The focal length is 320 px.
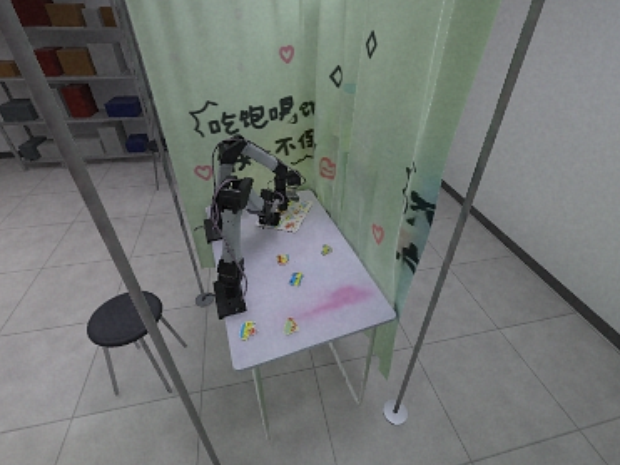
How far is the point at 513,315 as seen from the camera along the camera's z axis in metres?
2.07

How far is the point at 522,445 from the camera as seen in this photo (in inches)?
57.44

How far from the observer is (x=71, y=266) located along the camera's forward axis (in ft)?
8.05

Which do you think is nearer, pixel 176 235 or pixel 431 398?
pixel 431 398

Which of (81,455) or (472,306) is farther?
(472,306)

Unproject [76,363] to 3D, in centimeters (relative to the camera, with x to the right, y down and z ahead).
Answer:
(-129.5, 73.2, 182.3)

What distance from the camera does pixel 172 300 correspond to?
7.177 feet

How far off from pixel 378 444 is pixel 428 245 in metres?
1.63

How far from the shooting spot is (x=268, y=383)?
171.5 cm

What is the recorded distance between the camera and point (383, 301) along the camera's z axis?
121.0cm

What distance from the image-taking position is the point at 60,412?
5.301 ft

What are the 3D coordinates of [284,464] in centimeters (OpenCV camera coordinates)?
(-10.9, 103.2, 142.1)

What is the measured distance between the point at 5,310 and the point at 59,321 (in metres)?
0.40

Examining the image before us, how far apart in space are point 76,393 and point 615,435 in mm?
2695

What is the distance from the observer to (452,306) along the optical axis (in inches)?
83.70

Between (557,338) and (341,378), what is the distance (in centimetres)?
138.3

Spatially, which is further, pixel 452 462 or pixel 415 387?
pixel 415 387
